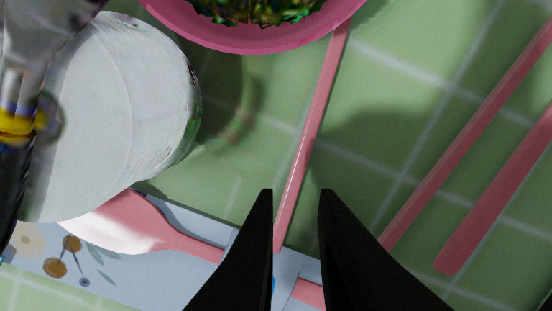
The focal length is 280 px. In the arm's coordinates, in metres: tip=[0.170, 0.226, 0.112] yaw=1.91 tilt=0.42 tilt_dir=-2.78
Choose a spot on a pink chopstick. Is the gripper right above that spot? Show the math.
Pink chopstick: pixel (307, 137)
Spot straight below the gripper: (290, 165)
Offset right in the picture ≈ 0.007 m
Offset up in the picture ≈ 0.013 m
Picture right, in the arm's axes = (cos(yaw), sin(yaw)) = (cos(1.91), sin(1.91)) = (-0.333, 0.943)
Picture up, in the arm's axes = (-sin(yaw), cos(yaw)) = (-0.943, -0.333)
Move = offset right × picture right + offset up × picture up = 0.007 × (-0.333, 0.943) + 0.013 × (-0.943, -0.333) = (-0.015, 0.002) m
Goal = tip + move = (0.170, 0.226) + (-0.015, 0.002) = (0.155, 0.228) m
Distance to move = √((-0.015)² + 0.002²) = 0.015 m
Lined up (within 0.02 m)? 0.015 < 0.02, so yes
